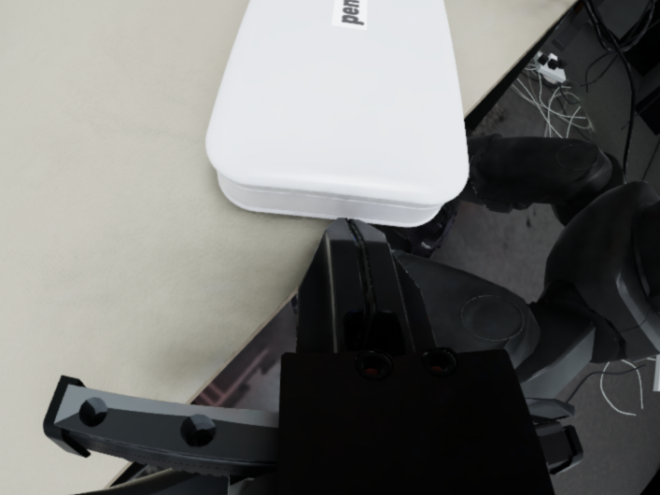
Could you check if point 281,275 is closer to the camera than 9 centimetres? no
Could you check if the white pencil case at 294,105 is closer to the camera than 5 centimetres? no
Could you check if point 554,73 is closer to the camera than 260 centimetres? yes
